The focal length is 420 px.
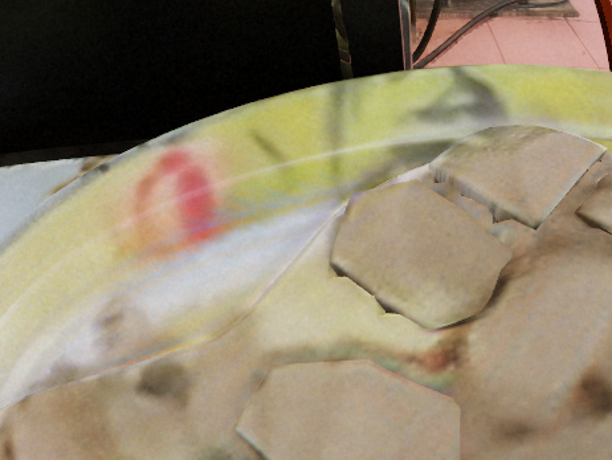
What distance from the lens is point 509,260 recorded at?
0.241ft

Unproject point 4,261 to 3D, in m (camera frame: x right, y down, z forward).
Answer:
(-0.088, 0.011, 0.101)

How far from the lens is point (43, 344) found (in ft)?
0.32

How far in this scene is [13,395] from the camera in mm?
90

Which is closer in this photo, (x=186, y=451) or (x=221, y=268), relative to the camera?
(x=186, y=451)

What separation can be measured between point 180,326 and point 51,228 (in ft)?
0.16

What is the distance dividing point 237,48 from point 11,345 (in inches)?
4.97

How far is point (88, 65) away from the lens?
15.9cm

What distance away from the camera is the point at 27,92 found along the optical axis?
0.17 m

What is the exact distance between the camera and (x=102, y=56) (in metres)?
0.15

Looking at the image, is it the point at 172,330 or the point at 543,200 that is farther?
the point at 172,330

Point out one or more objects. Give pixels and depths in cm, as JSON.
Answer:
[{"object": "meat slice", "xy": [331, 442], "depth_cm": 6.7}]

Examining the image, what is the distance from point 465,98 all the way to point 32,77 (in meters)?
0.20

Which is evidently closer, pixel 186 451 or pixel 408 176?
pixel 186 451

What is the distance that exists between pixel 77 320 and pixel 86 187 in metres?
0.04

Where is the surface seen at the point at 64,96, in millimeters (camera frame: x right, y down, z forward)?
(-119, -63, 174)

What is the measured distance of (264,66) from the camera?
0.491 ft

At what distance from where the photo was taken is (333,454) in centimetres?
6.5
